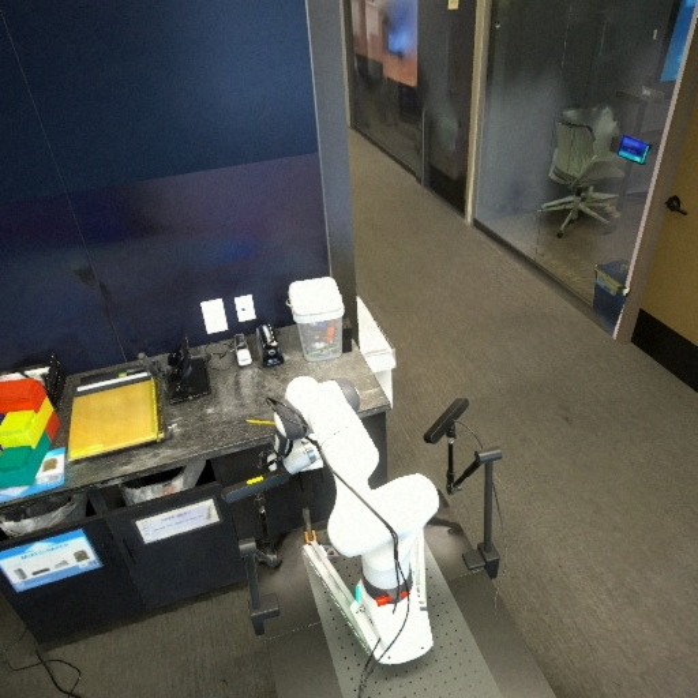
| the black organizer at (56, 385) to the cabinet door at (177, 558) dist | 82 centimetres |
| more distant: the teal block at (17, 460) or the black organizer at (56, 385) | the black organizer |
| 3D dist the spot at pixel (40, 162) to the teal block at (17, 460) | 95 centimetres |
